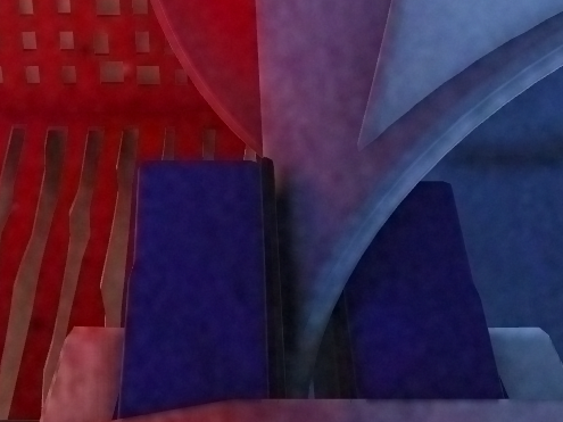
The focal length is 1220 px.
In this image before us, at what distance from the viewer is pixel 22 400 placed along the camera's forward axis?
0.599ft

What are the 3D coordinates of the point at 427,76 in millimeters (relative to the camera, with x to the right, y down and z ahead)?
(10, -9, 82)

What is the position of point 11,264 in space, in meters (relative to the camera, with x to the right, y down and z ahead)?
(-0.045, 0.009, 0.202)

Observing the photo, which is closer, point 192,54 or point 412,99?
point 412,99

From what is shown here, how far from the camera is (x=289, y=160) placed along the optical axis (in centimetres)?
10.3

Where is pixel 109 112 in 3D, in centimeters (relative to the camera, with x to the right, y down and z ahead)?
(-3.3, -1.9, 23.1)

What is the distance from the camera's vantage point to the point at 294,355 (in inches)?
3.48

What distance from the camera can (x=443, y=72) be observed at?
0.081m

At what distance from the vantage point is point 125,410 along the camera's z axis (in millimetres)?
76

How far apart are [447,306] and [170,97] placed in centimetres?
14.8

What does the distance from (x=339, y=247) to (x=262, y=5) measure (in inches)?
2.59

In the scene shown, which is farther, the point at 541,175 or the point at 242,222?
the point at 541,175

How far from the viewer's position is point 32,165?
22.0 cm

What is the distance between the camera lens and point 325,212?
3.46 inches

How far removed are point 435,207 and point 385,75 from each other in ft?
0.062

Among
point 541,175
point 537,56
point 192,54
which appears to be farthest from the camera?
point 541,175

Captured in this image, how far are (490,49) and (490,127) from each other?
11.5cm

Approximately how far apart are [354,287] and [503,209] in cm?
9.8

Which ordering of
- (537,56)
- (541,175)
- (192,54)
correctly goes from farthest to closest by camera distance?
1. (541,175)
2. (192,54)
3. (537,56)

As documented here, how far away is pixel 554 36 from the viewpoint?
0.076 m

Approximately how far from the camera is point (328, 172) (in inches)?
3.58

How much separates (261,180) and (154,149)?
0.124 m
